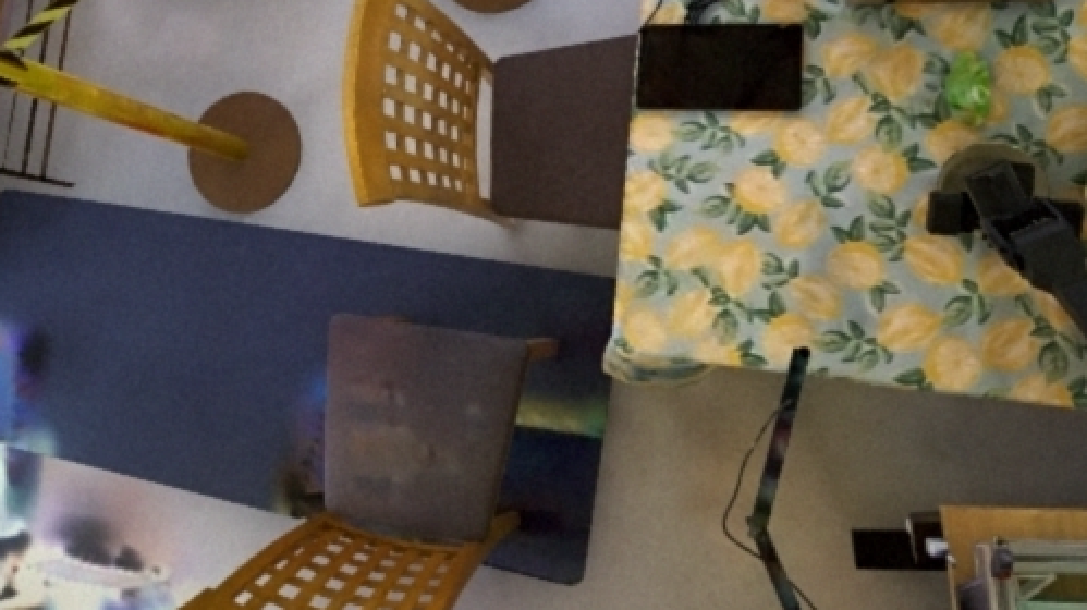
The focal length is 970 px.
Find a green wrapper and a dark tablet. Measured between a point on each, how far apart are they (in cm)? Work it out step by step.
Green wrapper: pixel (970, 107), depth: about 149.0 cm
Dark tablet: pixel (770, 53), depth: about 158.8 cm
Difference across the image: about 28.7 cm
Depth difference = 158.8 - 149.0 = 9.8 cm
Total distance = sqrt(difference across the image^2 + depth difference^2) = sqrt(28.7^2 + 9.8^2) = 30.3 cm
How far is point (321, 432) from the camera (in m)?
2.52
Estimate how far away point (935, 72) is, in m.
1.52
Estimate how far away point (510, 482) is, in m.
2.36
